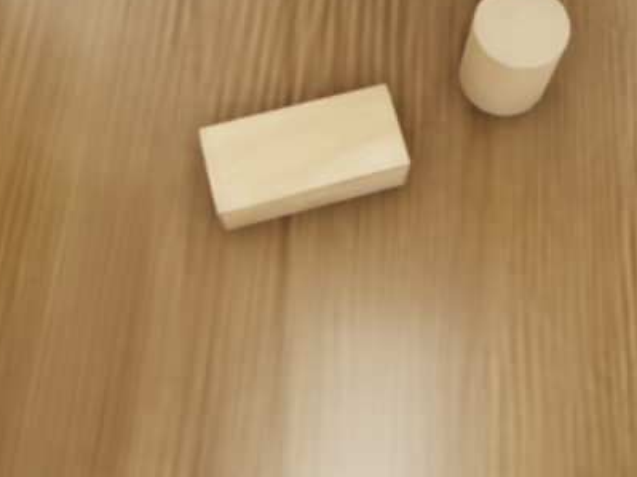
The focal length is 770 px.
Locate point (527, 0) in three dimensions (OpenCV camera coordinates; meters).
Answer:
(0.063, -0.072, 0.232)

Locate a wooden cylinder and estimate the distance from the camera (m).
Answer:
[503,43], 0.227 m

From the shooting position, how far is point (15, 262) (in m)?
0.243

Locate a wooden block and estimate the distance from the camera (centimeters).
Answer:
(299, 165), 23.5 centimeters

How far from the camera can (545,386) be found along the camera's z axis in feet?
0.741

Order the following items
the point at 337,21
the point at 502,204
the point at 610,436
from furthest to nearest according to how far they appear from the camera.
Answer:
1. the point at 337,21
2. the point at 502,204
3. the point at 610,436

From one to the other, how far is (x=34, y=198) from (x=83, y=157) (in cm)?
2.0

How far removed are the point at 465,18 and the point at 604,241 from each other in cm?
9.0

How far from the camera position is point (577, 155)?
24.9cm

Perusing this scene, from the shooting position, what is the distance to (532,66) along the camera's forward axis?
22.5 centimetres

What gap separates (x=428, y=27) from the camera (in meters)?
0.265

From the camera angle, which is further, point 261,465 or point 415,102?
point 415,102

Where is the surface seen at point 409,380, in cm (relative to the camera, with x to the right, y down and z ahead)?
(2.7, 4.2, 22.8)

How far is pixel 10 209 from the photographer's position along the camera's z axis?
248mm

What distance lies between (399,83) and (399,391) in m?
0.102

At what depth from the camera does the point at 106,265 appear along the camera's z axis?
0.792ft

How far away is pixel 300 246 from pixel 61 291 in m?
0.075

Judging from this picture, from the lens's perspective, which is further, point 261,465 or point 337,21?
point 337,21

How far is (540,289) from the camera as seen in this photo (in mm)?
235
